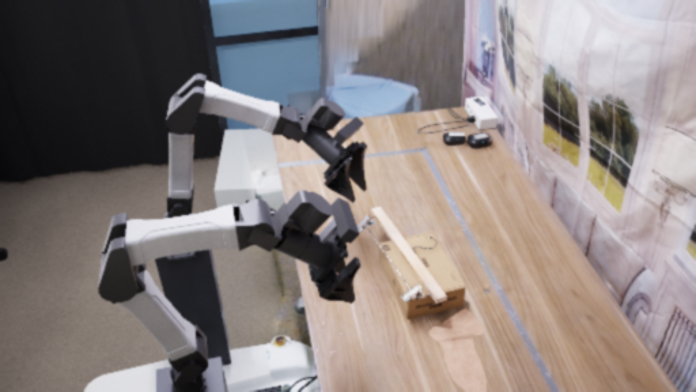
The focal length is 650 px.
Input: The tan wrap @ (464, 349) is how far from the camera (metres)?
Output: ~1.44 meters
Input: Need depth of the cardboard box @ (446, 272) from the camera. (Unit: metres)
Output: ~1.53 meters
Input: Along the viewing direction, how far away is the white electronic box @ (472, 108) (metres)?
Output: ~2.16 meters
Input: Determine whether pixel (362, 388) is positioned at a distance of less than 0.9 meters from the camera.
Output: no
Input: Please report the distance between the lens and pixel (360, 59). (Unit: metres)
Output: ~3.35 meters
Input: Is it pixel (222, 287) or pixel (558, 372) that's closer to the camera?
Output: pixel (558, 372)
Input: the depth at pixel (321, 312) (metres)?
Output: ~1.53 meters
